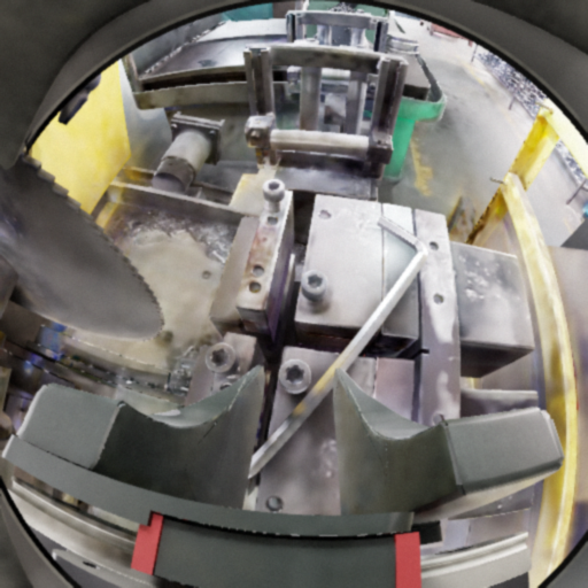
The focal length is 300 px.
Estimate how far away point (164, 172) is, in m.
0.696
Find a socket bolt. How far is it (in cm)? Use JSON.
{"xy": [288, 377], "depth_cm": 14.5}
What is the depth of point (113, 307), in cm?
20.9
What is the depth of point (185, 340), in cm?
53.4
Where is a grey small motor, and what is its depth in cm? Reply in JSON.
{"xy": [198, 134], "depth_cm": 77.8}
